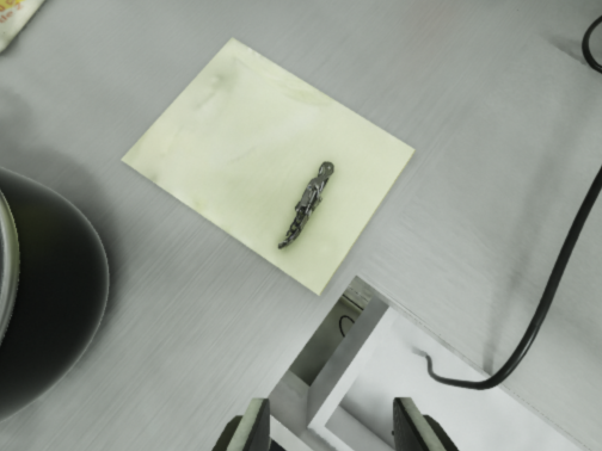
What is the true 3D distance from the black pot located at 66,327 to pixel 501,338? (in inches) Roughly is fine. 16 in
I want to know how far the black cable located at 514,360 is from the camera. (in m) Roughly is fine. 0.22 m
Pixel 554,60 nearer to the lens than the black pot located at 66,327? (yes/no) No
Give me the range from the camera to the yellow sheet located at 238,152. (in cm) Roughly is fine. 32 cm
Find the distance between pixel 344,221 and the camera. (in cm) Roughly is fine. 29 cm
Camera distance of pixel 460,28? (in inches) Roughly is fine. 14 in
